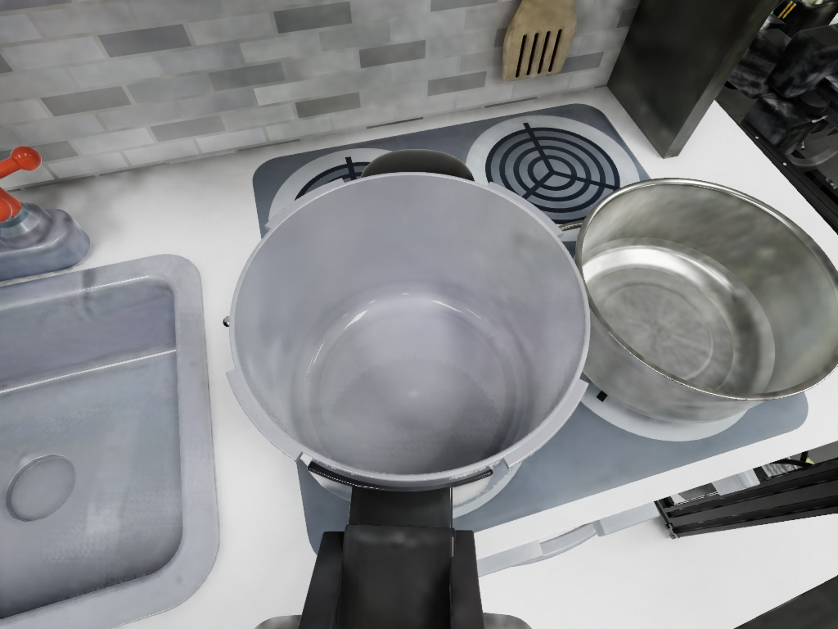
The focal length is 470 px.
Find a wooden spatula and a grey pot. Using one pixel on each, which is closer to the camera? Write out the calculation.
Wooden spatula: pixel (530, 37), depth ≈ 30.1 cm
Grey pot: pixel (457, 353), depth ≈ 24.2 cm
Compare the depths: 24.2 < 30.1
Answer: grey pot
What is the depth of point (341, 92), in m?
0.31
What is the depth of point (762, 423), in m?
0.24
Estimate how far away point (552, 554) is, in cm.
31.5
